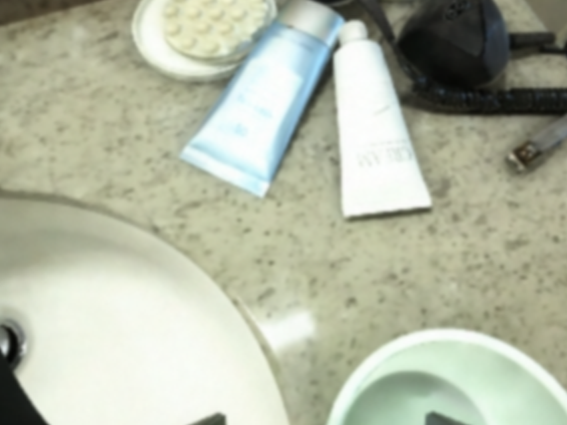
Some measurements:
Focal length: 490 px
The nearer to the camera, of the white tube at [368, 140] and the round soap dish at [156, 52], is the white tube.
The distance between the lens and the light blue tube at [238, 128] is 11in.
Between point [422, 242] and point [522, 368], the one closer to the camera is point [522, 368].
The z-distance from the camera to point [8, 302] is 16in.
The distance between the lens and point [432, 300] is 9in.
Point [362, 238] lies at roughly 10in from the camera.
